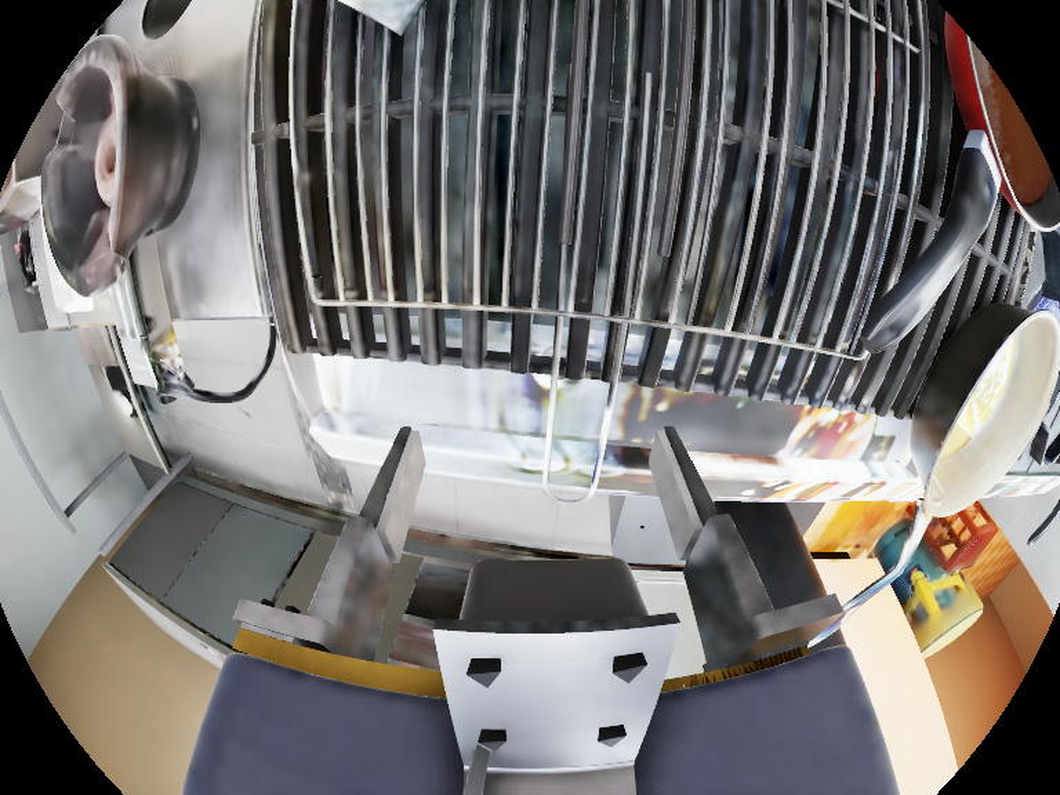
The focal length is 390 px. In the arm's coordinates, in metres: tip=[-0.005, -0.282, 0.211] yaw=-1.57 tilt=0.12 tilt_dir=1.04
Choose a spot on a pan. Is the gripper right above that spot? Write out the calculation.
Pan: pixel (966, 385)
Spot straight below the gripper: (554, 331)
Offset right in the image ≈ 0.274 m
Offset up in the image ≈ 0.031 m (measured in the arm's xy plane; from this camera angle, the point appears below the landing spot)
Image right, in the arm's axes = (cos(yaw), sin(yaw)) = (cos(-1.57), sin(-1.57)) = (0.001, -1.000)
Image up, in the arm's axes = (-sin(yaw), cos(yaw)) = (1.000, 0.001)
Move = offset right × image right + offset up × image up = 0.274 × (0.001, -1.000) + 0.031 × (1.000, 0.001) = (0.031, -0.274) m
Goal = tip + move = (-0.005, -0.282) + (0.031, -0.274) = (0.026, -0.556) m
Distance to move = √(0.031² + (-0.274)²) = 0.276 m
Lined up (within 0.02 m)? 0.276 ≥ 0.02, so no
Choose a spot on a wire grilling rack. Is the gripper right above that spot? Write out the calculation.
Wire grilling rack: pixel (329, 80)
Spot straight below the gripper: (554, 331)
Offset right in the image ≈ -0.109 m
Offset up in the image ≈ 0.160 m
Image right, in the arm's axes = (cos(yaw), sin(yaw)) = (cos(-1.57), sin(-1.57)) = (0.001, -1.000)
Image up, in the arm's axes = (-sin(yaw), cos(yaw)) = (1.000, 0.001)
Move = offset right × image right + offset up × image up = -0.109 × (0.001, -1.000) + 0.160 × (1.000, 0.001) = (0.160, 0.109) m
Goal = tip + move = (-0.005, -0.282) + (0.160, 0.109) = (0.155, -0.173) m
Distance to move = √(0.160² + 0.109²) = 0.194 m
Lined up (within 0.02 m)? 0.194 ≥ 0.02, so no
